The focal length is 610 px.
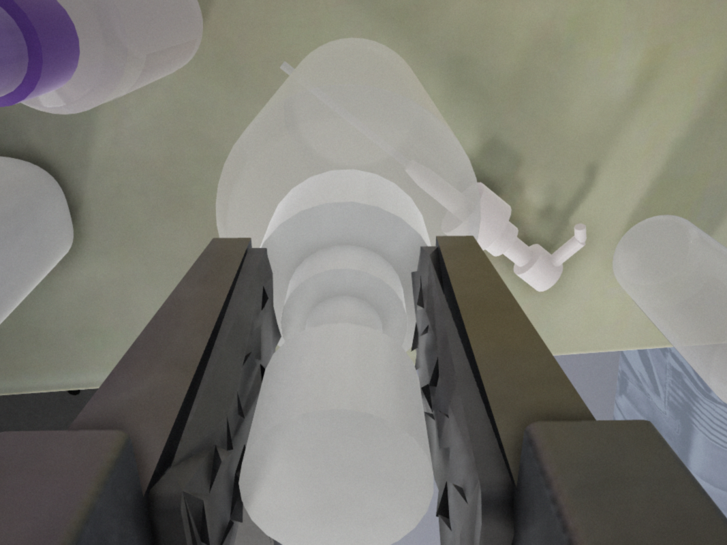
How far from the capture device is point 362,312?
67mm

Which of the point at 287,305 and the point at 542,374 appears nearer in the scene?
the point at 542,374

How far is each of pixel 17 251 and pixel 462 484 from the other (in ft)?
0.693

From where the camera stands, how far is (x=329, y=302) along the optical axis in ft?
0.226

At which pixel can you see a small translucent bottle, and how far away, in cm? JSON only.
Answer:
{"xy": [687, 265], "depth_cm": 21.8}

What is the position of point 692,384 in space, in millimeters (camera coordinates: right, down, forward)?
(268, 91, 491)

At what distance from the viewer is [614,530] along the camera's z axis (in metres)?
0.027

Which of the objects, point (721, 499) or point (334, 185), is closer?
point (334, 185)

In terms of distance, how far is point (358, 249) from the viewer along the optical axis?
0.246 ft

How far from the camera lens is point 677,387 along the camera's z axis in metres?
0.518

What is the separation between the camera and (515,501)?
0.118ft

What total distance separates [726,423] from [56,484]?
0.537 metres

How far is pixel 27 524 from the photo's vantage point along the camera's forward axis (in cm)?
2.7

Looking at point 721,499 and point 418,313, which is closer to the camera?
point 418,313

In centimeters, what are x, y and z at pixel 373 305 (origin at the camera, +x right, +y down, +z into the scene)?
(0.1, 0.4, 7.0)

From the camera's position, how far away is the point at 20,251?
0.697ft
